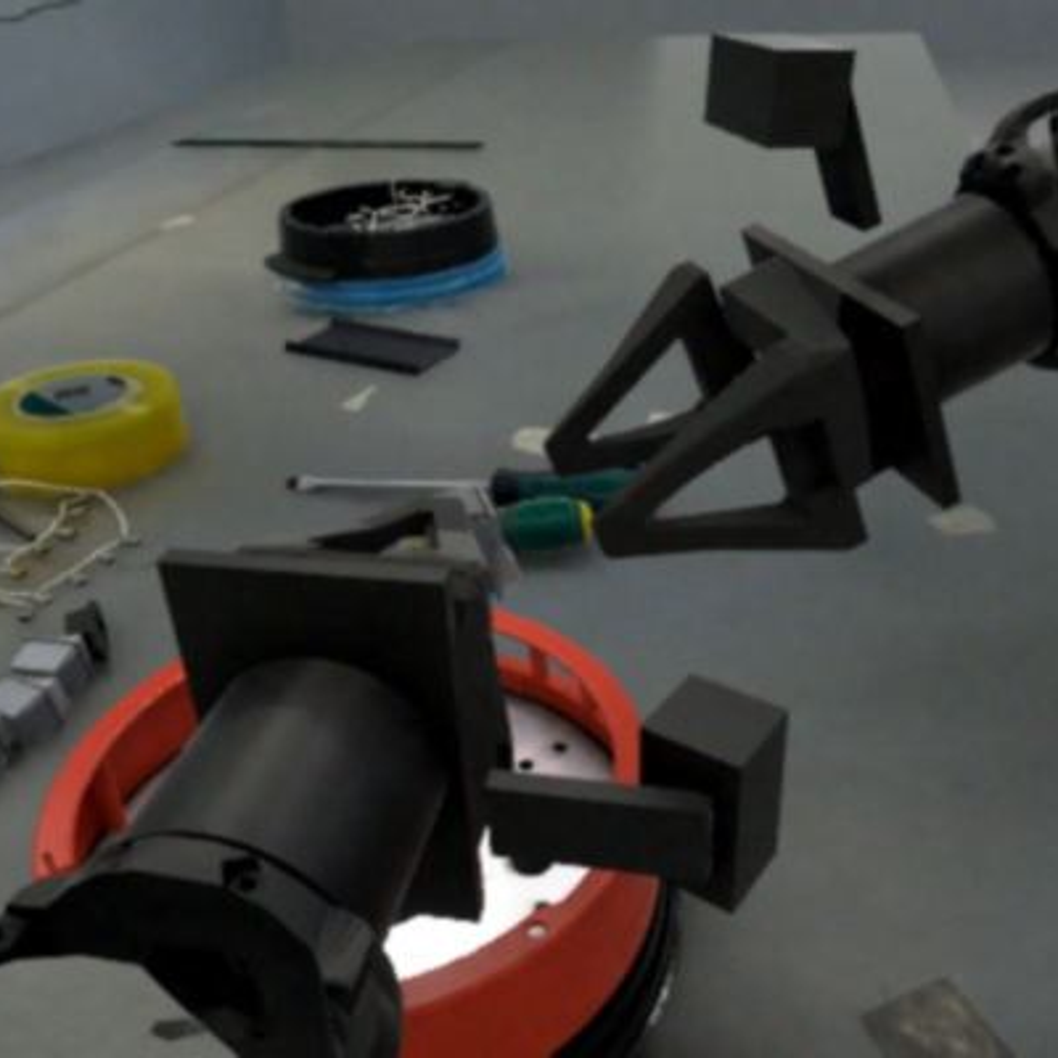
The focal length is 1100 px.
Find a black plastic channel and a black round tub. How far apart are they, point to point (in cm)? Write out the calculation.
Black plastic channel: at (427, 347), depth: about 95.3 cm
Black round tub: at (453, 234), depth: about 104.5 cm
Difference across the image: about 12.4 cm
Depth difference = 104.5 - 95.3 = 9.2 cm
Distance = sqrt(difference across the image^2 + depth difference^2) = sqrt(12.4^2 + 9.2^2) = 15.4 cm
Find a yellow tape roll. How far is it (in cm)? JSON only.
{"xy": [93, 416], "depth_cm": 74.5}
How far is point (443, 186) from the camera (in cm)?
116.3
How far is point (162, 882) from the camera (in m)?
0.190
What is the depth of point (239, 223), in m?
1.345
